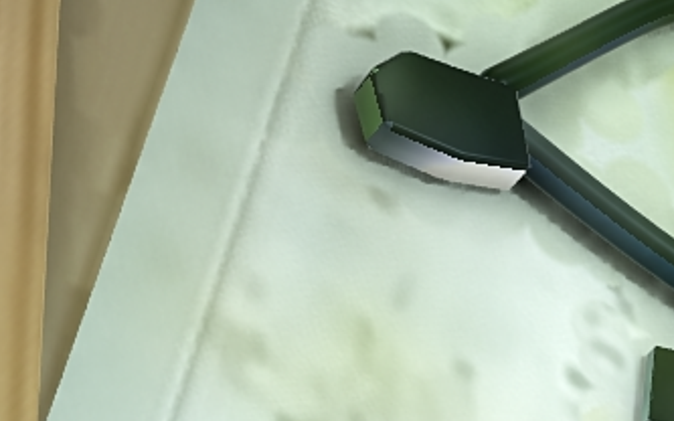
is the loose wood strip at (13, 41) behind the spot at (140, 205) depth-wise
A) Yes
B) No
B
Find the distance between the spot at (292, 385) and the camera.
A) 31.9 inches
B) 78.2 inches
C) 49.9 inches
A
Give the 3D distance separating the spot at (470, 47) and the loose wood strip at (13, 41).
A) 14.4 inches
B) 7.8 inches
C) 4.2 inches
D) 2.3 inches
B
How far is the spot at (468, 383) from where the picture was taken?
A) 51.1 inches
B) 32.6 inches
B
